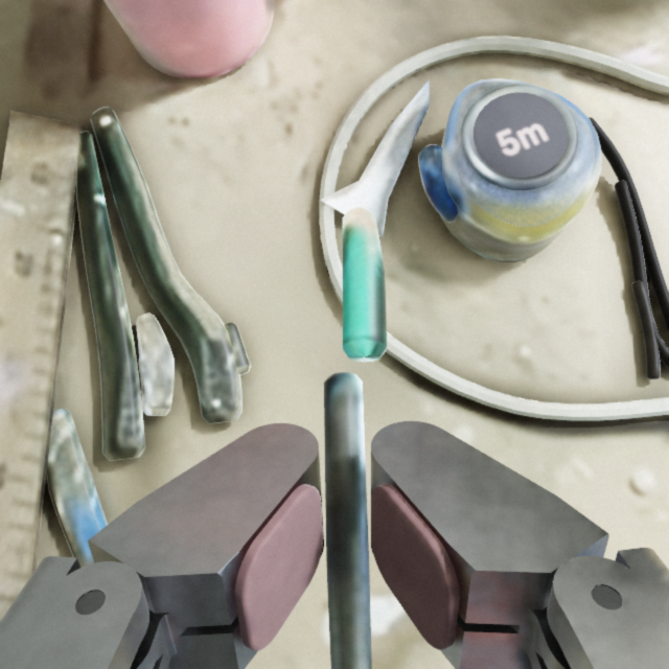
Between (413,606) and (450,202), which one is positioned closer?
(413,606)

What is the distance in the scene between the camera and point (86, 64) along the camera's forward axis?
0.327 m

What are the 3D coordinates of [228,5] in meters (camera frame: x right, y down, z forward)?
(-0.052, -0.160, 0.274)

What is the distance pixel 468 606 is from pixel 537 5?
0.326m

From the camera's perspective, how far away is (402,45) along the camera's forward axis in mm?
316

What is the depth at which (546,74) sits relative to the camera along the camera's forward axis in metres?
0.307

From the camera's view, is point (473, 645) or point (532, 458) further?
point (532, 458)

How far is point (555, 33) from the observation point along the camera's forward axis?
0.311 metres

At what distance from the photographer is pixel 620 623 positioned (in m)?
0.092

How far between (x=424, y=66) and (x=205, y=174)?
0.133 metres

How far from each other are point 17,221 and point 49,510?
152mm

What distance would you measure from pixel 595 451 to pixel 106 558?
0.757 ft

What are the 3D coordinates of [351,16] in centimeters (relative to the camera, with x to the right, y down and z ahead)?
(1.0, -18.1, 32.2)

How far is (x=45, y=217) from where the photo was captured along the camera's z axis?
302 mm

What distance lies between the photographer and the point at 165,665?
4.38 inches

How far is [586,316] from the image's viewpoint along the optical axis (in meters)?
0.281

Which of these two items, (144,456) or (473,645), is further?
(144,456)

